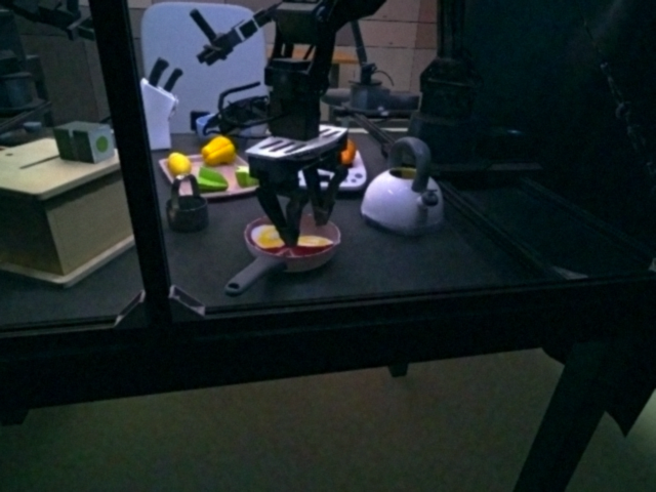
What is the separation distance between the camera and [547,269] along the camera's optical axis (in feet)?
1.678

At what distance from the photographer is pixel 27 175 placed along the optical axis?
1.470 feet

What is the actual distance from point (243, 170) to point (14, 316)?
395mm

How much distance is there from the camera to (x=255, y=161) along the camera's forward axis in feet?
1.379

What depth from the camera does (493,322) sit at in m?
0.471

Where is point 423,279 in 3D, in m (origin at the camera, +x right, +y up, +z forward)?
(0.114, -0.040, 0.514)

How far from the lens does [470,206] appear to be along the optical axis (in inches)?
26.40

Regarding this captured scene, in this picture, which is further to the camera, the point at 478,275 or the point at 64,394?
the point at 478,275

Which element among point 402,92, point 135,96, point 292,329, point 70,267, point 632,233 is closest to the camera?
point 135,96

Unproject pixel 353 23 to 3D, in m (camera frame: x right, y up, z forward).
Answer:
(0.069, 0.609, 1.179)

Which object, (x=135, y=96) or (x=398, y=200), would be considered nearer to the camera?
(x=135, y=96)

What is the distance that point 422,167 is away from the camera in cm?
57.8

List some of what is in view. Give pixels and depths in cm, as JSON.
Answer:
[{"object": "kettle", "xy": [406, 190], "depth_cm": 60.2}, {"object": "round metal kitchenware", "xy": [190, 215], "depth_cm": 57.8}, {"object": "green toy vegetable", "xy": [209, 183], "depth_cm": 67.8}]

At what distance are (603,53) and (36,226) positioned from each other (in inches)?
30.87

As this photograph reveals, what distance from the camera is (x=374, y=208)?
0.621m

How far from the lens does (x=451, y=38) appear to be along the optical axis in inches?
27.96

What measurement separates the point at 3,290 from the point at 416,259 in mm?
468

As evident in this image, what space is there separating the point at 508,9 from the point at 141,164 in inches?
33.67
